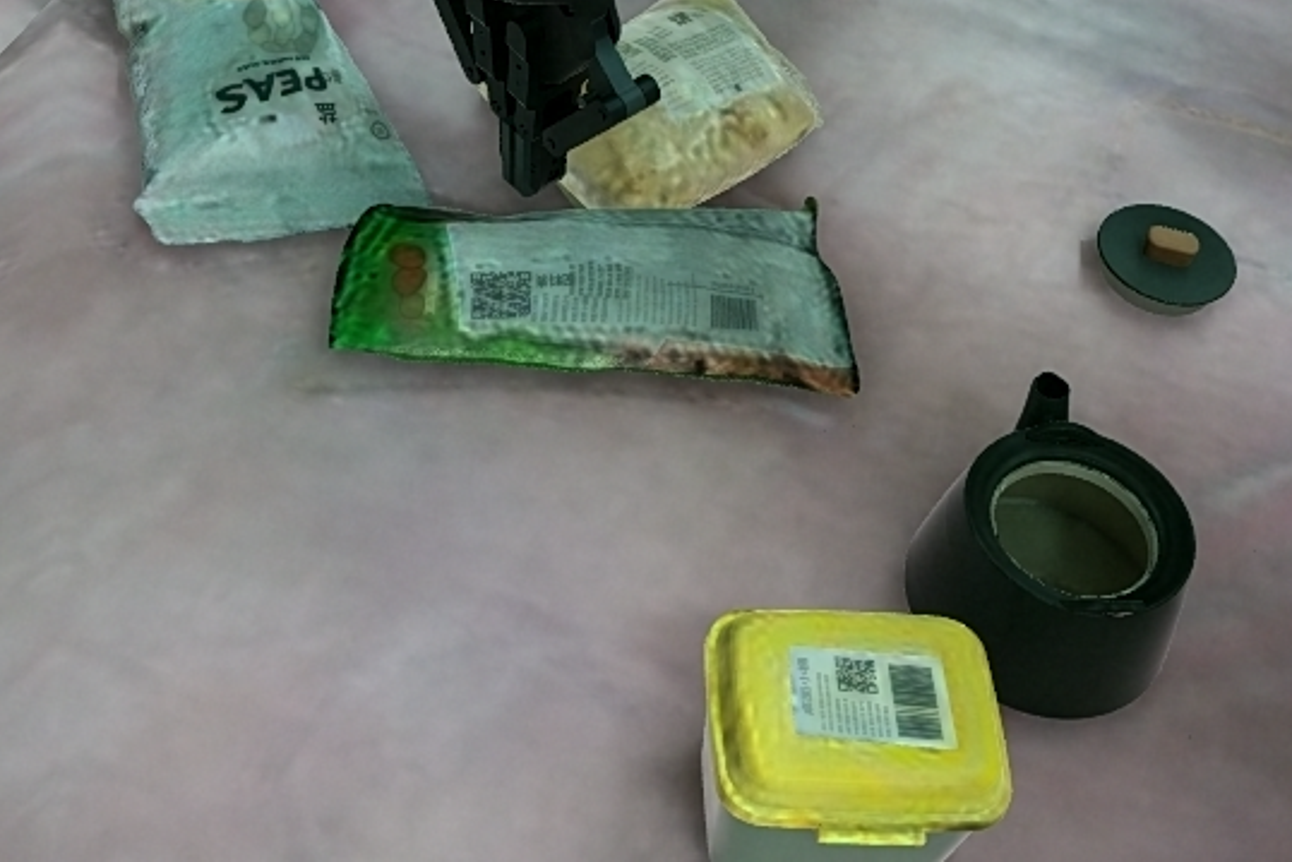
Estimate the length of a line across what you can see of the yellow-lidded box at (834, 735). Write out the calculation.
True size ≈ 9.0 cm
Edge pixels: (704, 735), (1003, 735)
Apparent size = 1003 − 704 = 299 px
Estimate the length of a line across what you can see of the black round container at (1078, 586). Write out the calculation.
True size ≈ 9.7 cm
Edge pixels: (961, 475), (1162, 666)
Apparent size = √((1162 − 961)² + (666 − 475)²) = 277 px
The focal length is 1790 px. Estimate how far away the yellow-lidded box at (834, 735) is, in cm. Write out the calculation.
Depth = focal length × true size / apparent size = 1790 × 9.0 / 299 = 53.9 cm
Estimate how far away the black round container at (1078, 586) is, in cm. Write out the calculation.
Depth = focal length × true size / apparent size = 1790 × 9.7 / 277 = 62.7 cm
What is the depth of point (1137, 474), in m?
0.635
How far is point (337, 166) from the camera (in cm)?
76.1
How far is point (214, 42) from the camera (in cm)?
77.6
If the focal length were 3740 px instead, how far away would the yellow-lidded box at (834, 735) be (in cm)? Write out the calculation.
Depth = focal length × true size / apparent size = 3740 × 9.0 / 299 = 112.6 cm
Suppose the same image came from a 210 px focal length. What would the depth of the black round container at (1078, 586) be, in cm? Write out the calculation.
Depth = focal length × true size / apparent size = 210 × 9.7 / 277 = 7.4 cm
